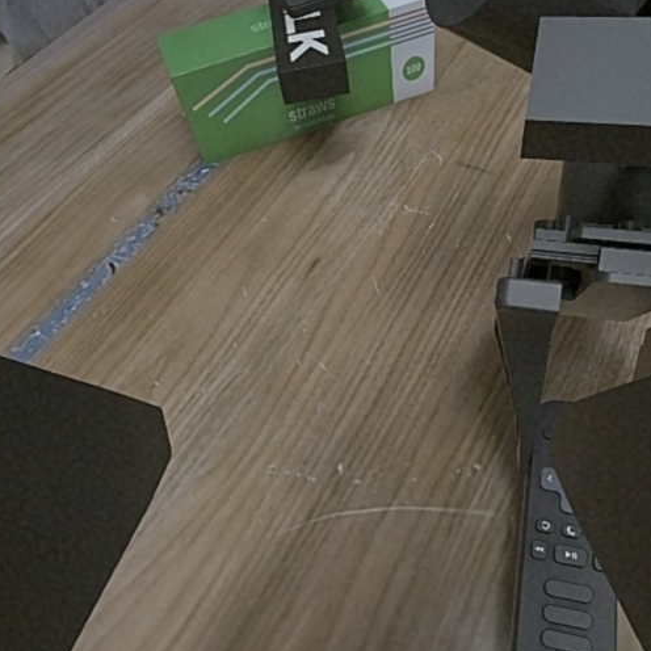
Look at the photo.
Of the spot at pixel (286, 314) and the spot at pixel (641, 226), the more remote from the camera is the spot at pixel (286, 314).
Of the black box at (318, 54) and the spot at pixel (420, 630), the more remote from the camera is the black box at (318, 54).
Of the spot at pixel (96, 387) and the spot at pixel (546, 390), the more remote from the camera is the spot at pixel (546, 390).
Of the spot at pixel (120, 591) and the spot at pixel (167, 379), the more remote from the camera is the spot at pixel (167, 379).
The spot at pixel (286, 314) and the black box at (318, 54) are 0.162 m apart.
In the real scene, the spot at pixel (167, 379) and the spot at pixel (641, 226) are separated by 0.273 m, point to point.
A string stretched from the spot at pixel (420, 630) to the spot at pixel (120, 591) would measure 0.152 m.
